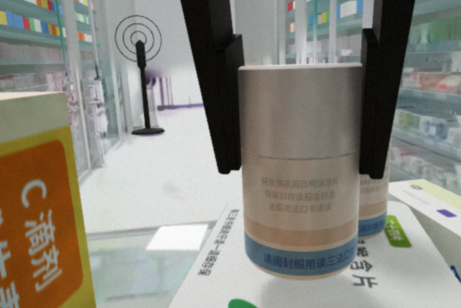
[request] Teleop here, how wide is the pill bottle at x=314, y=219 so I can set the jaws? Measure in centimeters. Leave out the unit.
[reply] 4
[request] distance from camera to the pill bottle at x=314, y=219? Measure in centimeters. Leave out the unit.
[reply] 11
